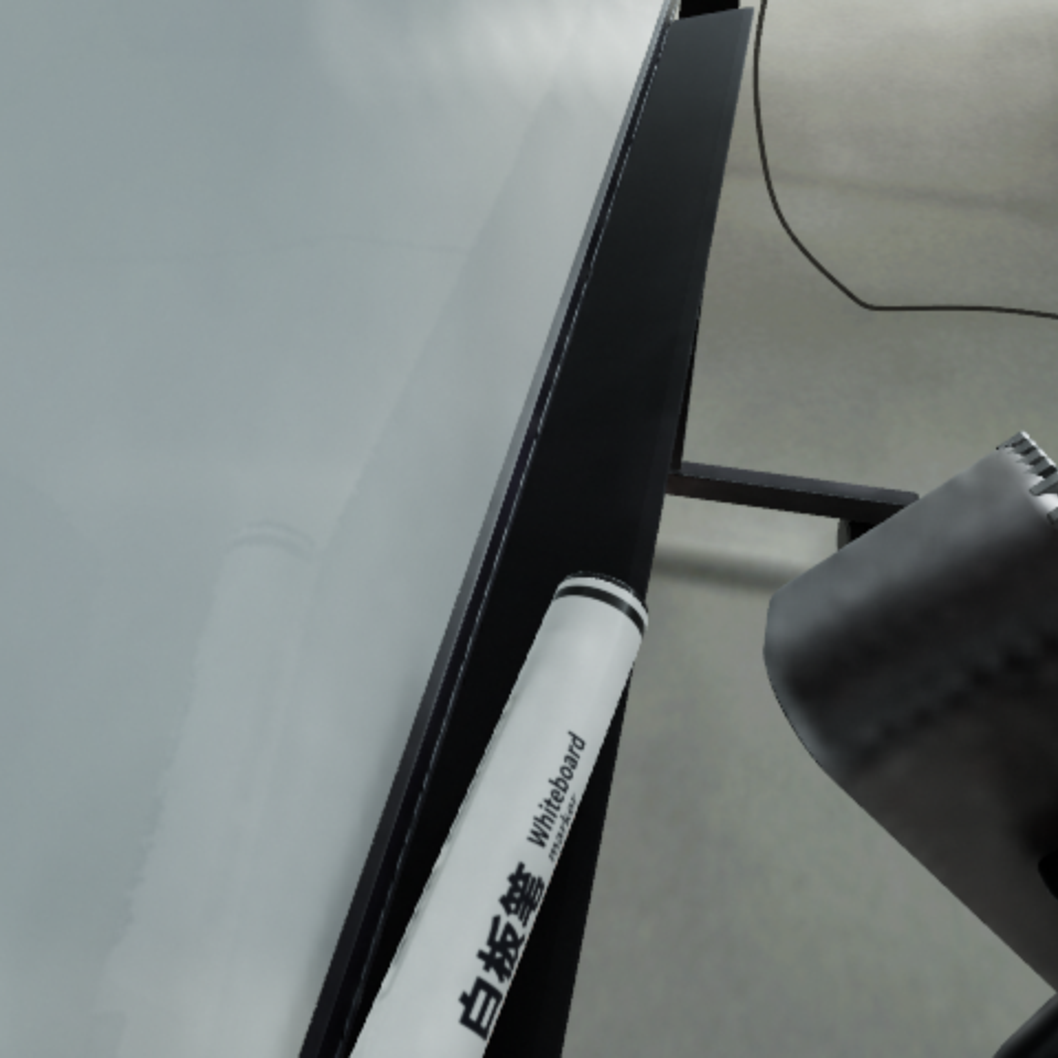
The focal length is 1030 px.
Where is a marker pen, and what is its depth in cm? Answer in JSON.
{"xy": [441, 955], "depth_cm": 12.8}
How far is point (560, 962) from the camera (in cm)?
15.5
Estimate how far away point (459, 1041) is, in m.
0.12
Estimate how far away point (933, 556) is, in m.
0.07
